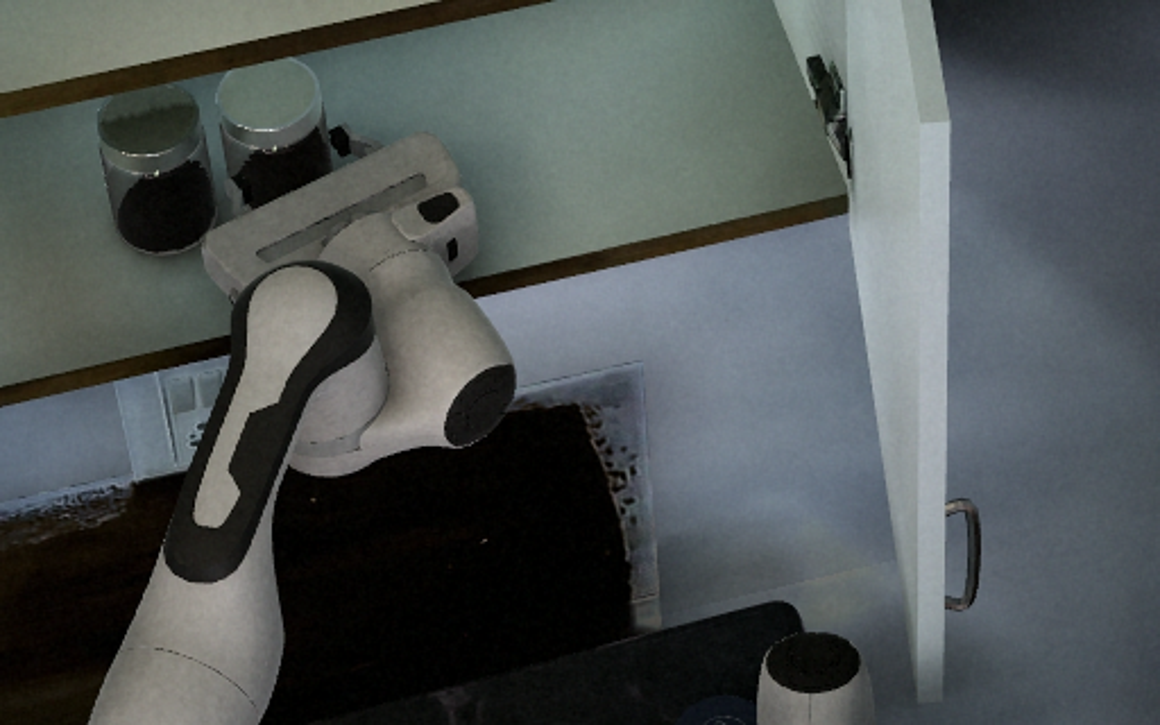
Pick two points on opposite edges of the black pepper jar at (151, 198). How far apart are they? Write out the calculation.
Real size: about 8.0 cm
Edge pixels: (111, 207), (215, 184)
Size in the image = sqrt((215 - 111)^2 + (207 - 184)^2) = 107 px
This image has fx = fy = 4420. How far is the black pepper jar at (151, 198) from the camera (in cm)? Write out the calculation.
Depth = focal length * real size / size in the image = 4420 * 8.0 / 107 = 330.5 cm
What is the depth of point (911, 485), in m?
2.969
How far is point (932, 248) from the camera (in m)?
2.726
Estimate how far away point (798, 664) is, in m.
3.233
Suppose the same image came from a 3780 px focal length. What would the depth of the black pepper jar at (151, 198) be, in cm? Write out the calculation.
Depth = focal length * real size / size in the image = 3780 * 8.0 / 107 = 282.6 cm
